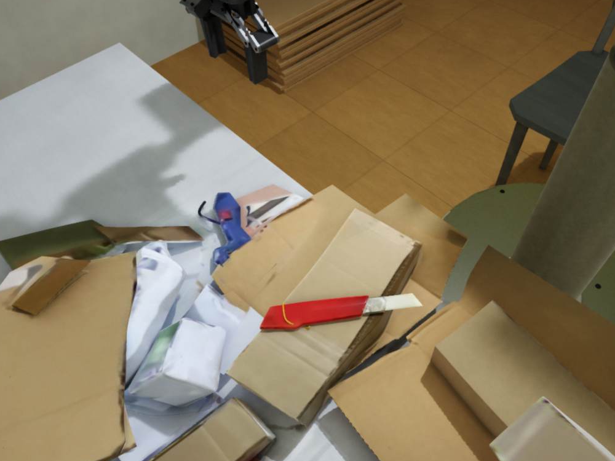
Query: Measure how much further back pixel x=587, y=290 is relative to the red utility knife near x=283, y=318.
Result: Approximately 556 millimeters.
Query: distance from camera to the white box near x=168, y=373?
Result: Depth: 547 millimeters.
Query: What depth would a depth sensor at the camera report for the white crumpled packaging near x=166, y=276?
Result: It's about 608 millimeters away.
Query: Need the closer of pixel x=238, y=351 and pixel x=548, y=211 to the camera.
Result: Pixel x=238, y=351 is closer to the camera.
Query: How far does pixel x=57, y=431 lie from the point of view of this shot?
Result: That's 455 millimeters.
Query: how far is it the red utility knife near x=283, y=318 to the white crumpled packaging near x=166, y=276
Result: approx 153 millimeters
